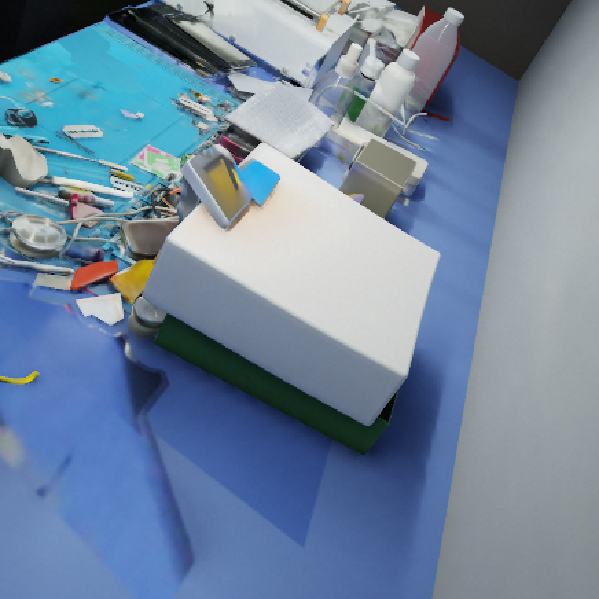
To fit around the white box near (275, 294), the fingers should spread 0.220 metres.
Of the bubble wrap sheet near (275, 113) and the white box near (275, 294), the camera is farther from the bubble wrap sheet.
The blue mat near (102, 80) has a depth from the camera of 0.928 metres.
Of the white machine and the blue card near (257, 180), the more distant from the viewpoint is the white machine.
